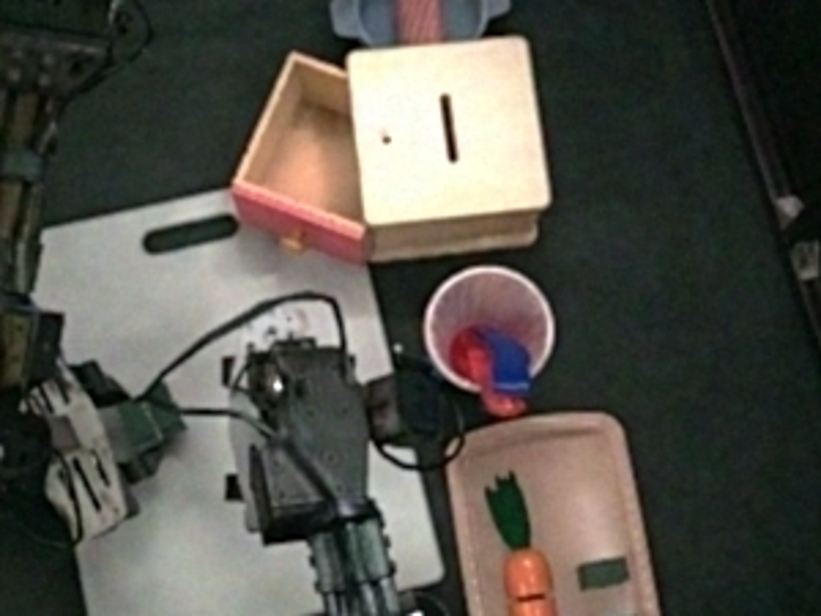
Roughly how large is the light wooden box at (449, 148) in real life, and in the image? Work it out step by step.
True span ~ 18.1 cm
Endpoints: (438, 44), (461, 251)
Apparent span = sqrt((461 - 438)**2 + (251 - 44)**2) = 208 px
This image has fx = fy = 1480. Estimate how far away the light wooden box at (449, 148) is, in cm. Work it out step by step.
Distance = focal length * true span / apparent span = 1480 * 18.1 / 208 = 128.8 cm
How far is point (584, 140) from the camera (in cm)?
131.4
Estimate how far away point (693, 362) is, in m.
1.266
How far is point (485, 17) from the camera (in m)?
1.281
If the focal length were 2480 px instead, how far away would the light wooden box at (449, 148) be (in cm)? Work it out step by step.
Distance = focal length * true span / apparent span = 2480 * 18.1 / 208 = 215.8 cm
